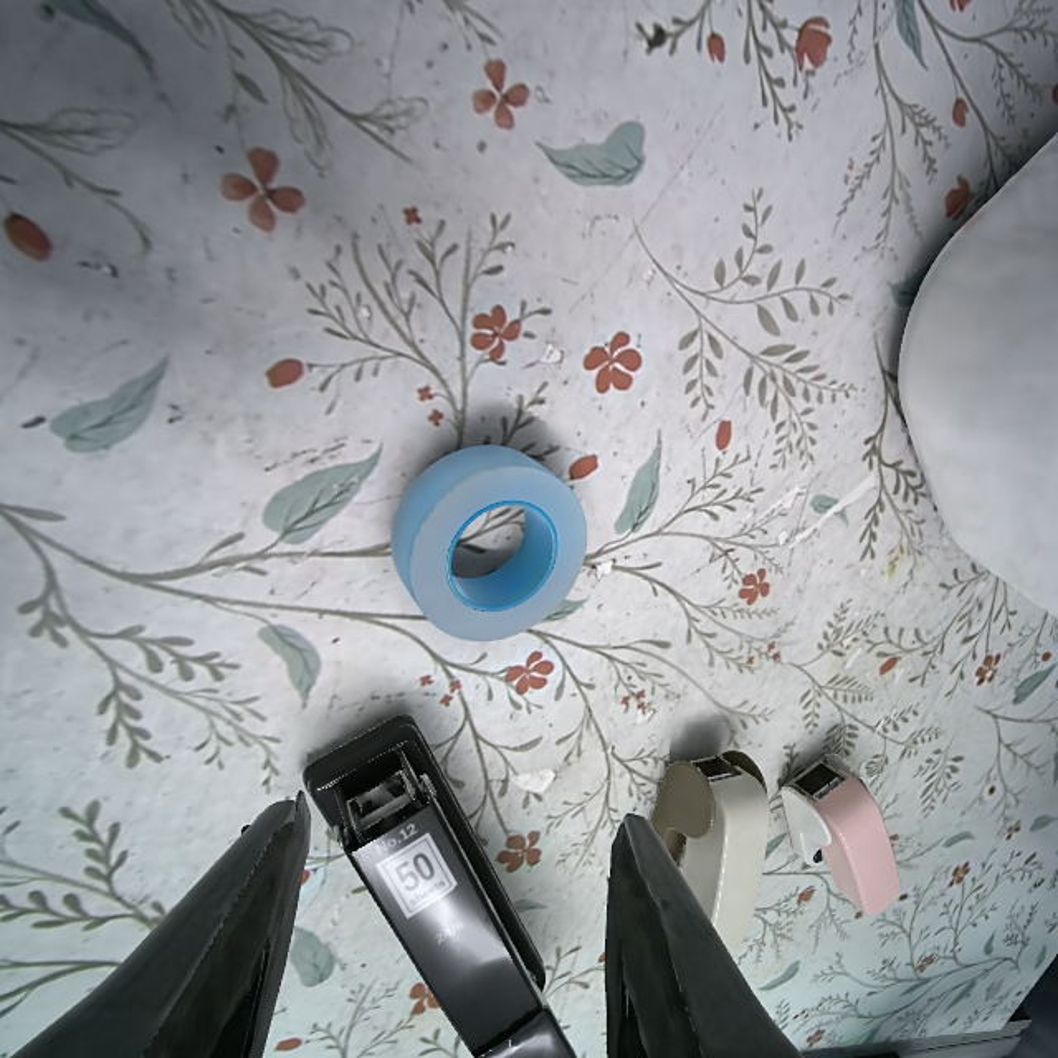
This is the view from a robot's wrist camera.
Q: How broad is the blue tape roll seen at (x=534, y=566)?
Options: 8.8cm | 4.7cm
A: 4.7cm
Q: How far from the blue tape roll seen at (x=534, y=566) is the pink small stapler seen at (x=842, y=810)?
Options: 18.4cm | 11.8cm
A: 18.4cm
